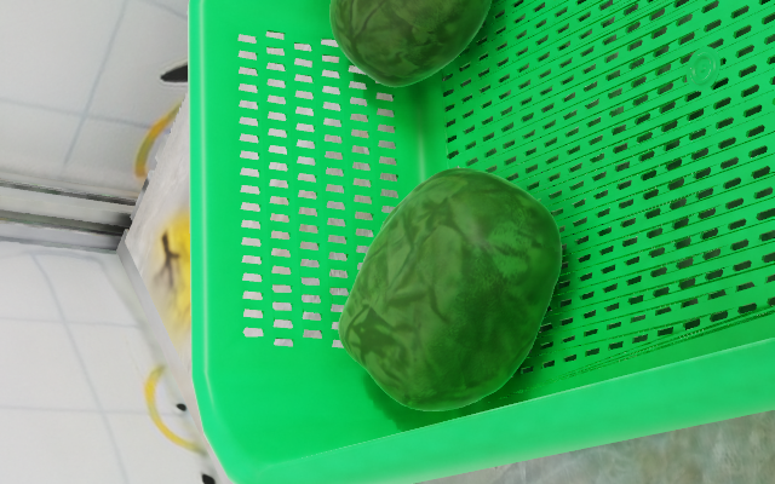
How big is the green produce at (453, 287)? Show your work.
Actual size ~ 8.9 cm
Endpoints: (404, 406), (501, 176)
Size in the image = sqrt((501 - 404)**2 + (406 - 176)**2) = 250 px
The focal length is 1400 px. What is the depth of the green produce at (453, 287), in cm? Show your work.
Depth = focal length * actual size / size in the image = 1400 * 8.9 / 250 = 49.8 cm
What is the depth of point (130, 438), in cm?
76.2
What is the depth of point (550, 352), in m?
0.512
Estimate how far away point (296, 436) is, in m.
0.514
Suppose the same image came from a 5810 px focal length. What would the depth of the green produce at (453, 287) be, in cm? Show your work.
Depth = focal length * actual size / size in the image = 5810 * 8.9 / 250 = 206.8 cm
